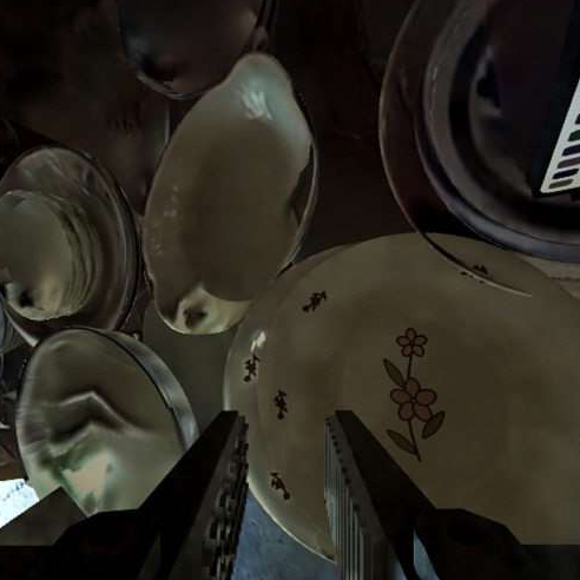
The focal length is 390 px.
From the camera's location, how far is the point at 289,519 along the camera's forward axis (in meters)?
0.244

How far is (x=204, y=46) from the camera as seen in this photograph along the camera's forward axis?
0.302m

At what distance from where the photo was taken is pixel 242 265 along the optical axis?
0.296 metres

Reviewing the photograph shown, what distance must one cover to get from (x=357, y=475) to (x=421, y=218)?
17.4 cm

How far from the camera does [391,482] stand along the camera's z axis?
2.53 inches

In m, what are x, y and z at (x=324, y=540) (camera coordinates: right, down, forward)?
(0.021, 0.153, 0.237)

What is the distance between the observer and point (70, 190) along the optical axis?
0.355 meters

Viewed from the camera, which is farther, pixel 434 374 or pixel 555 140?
pixel 434 374

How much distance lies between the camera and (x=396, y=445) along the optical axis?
0.233 m

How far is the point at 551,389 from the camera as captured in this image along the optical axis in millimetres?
193

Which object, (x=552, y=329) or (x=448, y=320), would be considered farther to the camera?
(x=448, y=320)

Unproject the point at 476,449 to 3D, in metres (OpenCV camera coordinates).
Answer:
(0.103, 0.088, 0.214)

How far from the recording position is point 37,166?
1.150ft

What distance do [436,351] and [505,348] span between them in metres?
0.035

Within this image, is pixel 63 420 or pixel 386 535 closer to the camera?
pixel 386 535

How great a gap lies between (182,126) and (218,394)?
23.6 centimetres

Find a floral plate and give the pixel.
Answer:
[256, 317]

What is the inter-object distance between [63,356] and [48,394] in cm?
2.7
